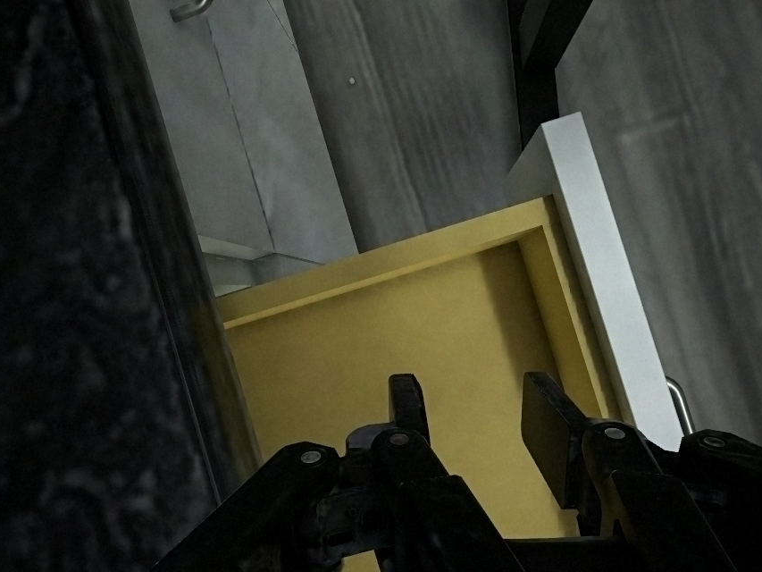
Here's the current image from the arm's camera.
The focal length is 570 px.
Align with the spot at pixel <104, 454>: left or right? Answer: left
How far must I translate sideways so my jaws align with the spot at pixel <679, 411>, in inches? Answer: right: 5.8 inches
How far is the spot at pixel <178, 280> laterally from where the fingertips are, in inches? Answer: left: 4.1 inches
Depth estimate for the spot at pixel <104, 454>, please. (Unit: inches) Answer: 8.7 inches
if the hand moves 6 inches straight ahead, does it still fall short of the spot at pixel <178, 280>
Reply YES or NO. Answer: NO
